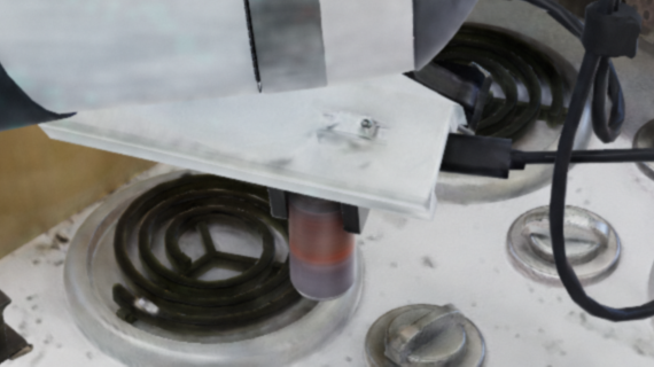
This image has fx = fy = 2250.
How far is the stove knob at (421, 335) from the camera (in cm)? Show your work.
Actual span ~ 3.5 cm
Endpoints: (385, 335), (465, 335)
Span in the image = 465 - 385 = 80 px
Distance from the camera = focal length * actual span / span in the image = 2250 * 3.5 / 80 = 98.4 cm
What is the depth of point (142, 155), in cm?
73.3
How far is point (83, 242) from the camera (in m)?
1.02
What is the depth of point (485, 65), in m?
1.11
